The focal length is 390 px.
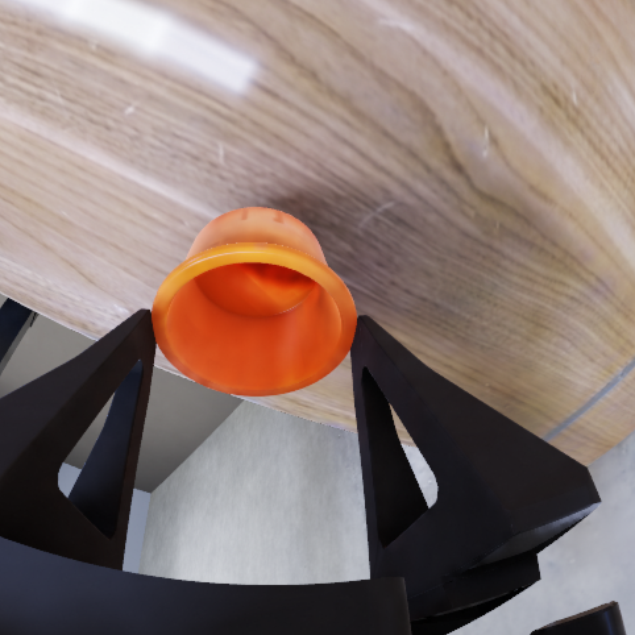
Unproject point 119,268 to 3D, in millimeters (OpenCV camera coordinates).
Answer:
(-95, -22, 170)

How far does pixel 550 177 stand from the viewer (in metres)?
0.160

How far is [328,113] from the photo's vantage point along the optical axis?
133mm

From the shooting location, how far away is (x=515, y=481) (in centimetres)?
4.9

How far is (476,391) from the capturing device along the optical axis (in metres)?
0.268

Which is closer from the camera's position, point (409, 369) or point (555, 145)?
point (409, 369)

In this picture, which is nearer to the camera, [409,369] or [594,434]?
[409,369]

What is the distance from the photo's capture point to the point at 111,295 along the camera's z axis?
18.1 cm

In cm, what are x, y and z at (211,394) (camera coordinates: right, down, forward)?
(-45.0, 34.5, 165.4)

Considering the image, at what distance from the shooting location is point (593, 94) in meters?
0.132

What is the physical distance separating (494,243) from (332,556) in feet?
2.985

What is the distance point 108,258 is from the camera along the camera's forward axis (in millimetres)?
166

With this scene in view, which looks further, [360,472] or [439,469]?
[360,472]

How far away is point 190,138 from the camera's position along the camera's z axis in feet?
0.437

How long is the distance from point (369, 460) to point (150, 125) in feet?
0.450

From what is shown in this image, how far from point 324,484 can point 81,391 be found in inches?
40.82

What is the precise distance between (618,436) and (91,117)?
64.0cm
